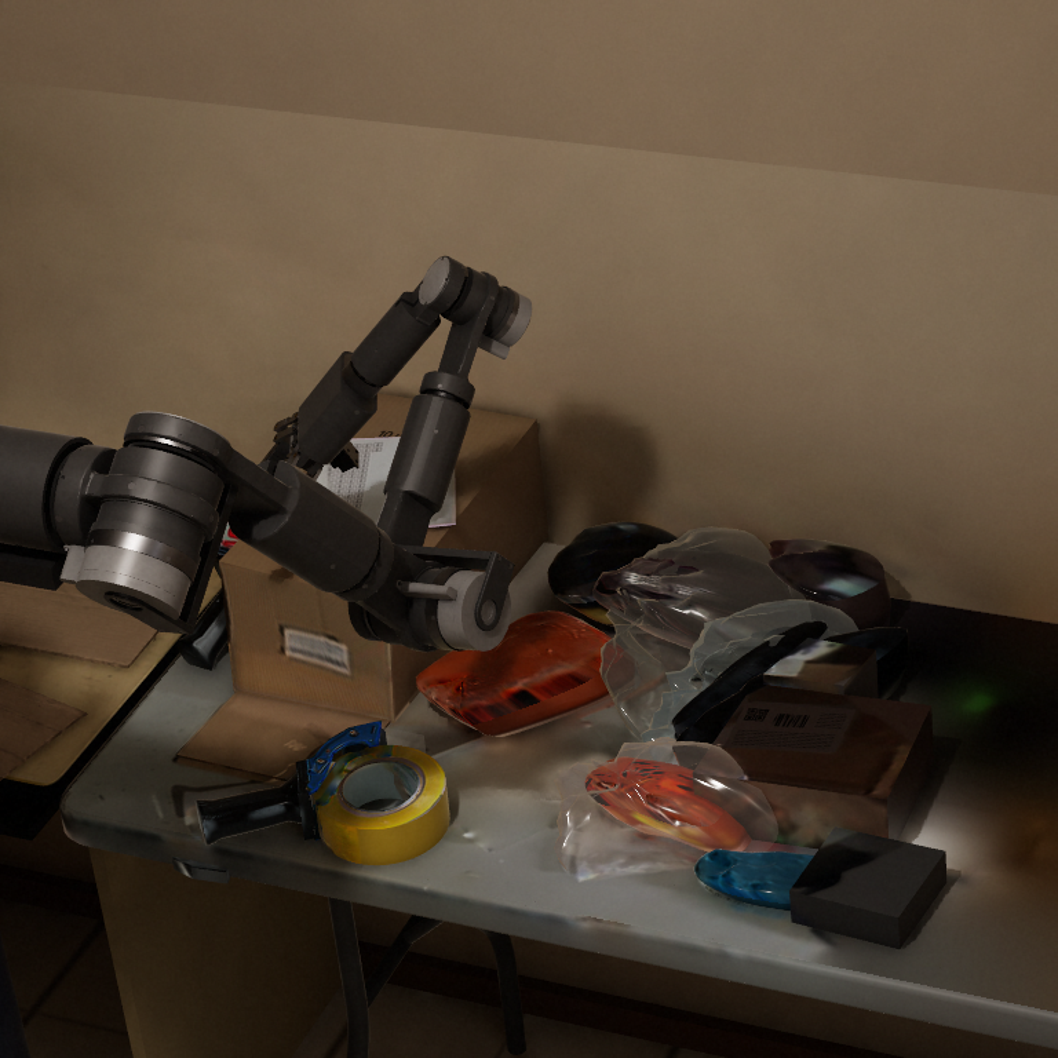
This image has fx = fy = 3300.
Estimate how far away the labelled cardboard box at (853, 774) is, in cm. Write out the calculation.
Real span ≈ 19.8 cm
Endpoints: (734, 759), (924, 783)
Span in pixels = sqrt((924 - 734)^2 + (783 - 759)^2) = 192 px
Depth = focal length * real span / span in pixels = 3300 * 19.8 / 192 = 340.3 cm
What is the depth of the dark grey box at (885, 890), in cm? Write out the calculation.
Real span ≈ 12.7 cm
Endpoints: (803, 870), (932, 902)
Span in pixels = sqrt((932 - 803)^2 + (902 - 870)^2) = 133 px
Depth = focal length * real span / span in pixels = 3300 * 12.7 / 133 = 315.1 cm
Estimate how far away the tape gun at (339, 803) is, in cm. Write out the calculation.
Real span ≈ 25.0 cm
Endpoints: (204, 837), (444, 777)
Span in pixels = sqrt((444 - 204)^2 + (837 - 777)^2) = 247 px
Depth = focal length * real span / span in pixels = 3300 * 25.0 / 247 = 334.0 cm
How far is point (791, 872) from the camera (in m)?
3.213
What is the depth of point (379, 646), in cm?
347.4
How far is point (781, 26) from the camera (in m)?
3.315
